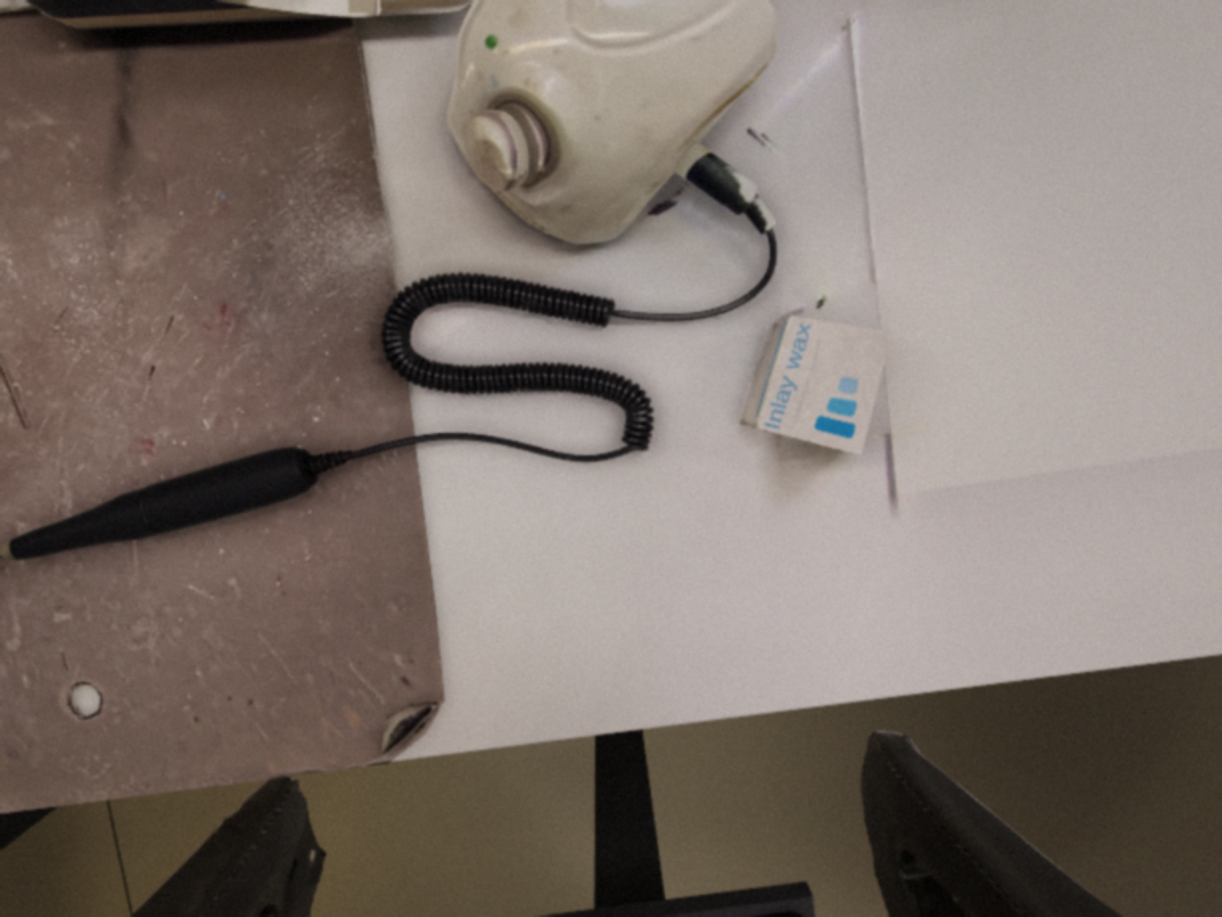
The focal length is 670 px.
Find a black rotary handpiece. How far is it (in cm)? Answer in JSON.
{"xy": [172, 503], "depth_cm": 33.2}
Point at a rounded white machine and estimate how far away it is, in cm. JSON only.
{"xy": [622, 109], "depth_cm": 28.5}
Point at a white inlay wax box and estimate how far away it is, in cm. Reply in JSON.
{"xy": [793, 382], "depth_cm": 31.5}
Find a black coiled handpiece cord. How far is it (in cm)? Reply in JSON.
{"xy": [559, 304], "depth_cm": 34.3}
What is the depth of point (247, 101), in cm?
34.0
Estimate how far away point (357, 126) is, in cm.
34.3
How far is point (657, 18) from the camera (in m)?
0.274
